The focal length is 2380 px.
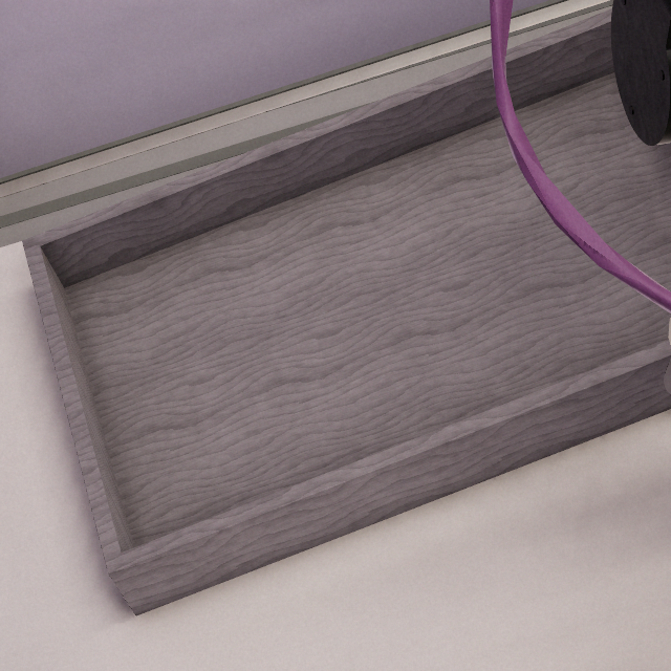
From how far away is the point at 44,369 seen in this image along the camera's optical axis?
1163 mm

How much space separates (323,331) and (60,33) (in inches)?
8.61

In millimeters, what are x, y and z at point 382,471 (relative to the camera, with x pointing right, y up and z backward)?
(20, -59, -1033)

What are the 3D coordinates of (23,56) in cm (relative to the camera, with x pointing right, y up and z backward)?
(-16.0, 14.3, -121.6)

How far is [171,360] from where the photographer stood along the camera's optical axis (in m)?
1.14

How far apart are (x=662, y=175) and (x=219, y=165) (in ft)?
0.70

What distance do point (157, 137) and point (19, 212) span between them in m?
0.08

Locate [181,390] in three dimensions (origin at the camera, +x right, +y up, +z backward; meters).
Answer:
(-0.073, -0.026, -1.128)

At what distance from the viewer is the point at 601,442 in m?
1.06

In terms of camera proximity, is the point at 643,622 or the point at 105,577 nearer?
the point at 643,622

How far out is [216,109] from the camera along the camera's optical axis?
1273 mm

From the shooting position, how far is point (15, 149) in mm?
1269

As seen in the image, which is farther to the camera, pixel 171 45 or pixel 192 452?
pixel 171 45

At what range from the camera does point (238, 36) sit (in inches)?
48.60

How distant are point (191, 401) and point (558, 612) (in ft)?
0.71

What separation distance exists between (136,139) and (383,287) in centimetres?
21.0

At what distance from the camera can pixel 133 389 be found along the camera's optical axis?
1135 mm

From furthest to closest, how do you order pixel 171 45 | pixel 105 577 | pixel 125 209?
pixel 171 45 > pixel 125 209 > pixel 105 577

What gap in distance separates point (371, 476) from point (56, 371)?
0.17 metres

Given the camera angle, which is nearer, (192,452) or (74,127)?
(192,452)

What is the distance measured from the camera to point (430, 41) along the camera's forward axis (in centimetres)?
126.2

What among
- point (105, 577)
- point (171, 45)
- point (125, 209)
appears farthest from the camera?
point (171, 45)

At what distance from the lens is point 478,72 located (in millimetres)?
1149
